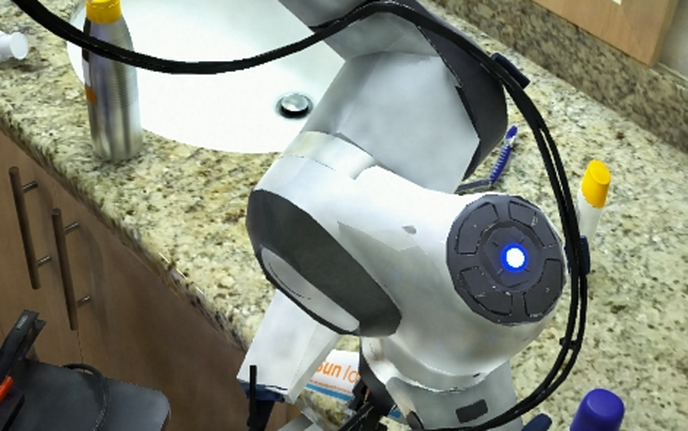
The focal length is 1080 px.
Could you estimate how far the spray bottle near column 121, row 91 is from the camera? Use metres. Reply in plain English.
Roughly 1.10 metres.
depth from camera for pixel column 357, row 306
Use metres. Reply in plain English.
0.58 metres from the camera.
Find which of pixel column 485, row 390 and pixel column 604, row 63 lies farther from the camera. Reply in plain English.
Pixel column 604, row 63 is further.
Give me the depth of pixel column 679, row 323. Use metres. Reply in plain English.
It's about 1.04 metres away.
In this picture, how far from the camera is pixel column 60, row 170? Use metres. Reply in plain English.
I'd say 1.15 metres.
How far does pixel column 269, row 159 lie from the point of view of this shot? Use metres. Reply in plain English.
It's about 1.17 metres away.
Compute the depth of pixel column 624, row 254 in camera coordinates. Use metres. Reply in plain English.
Around 1.10 metres.
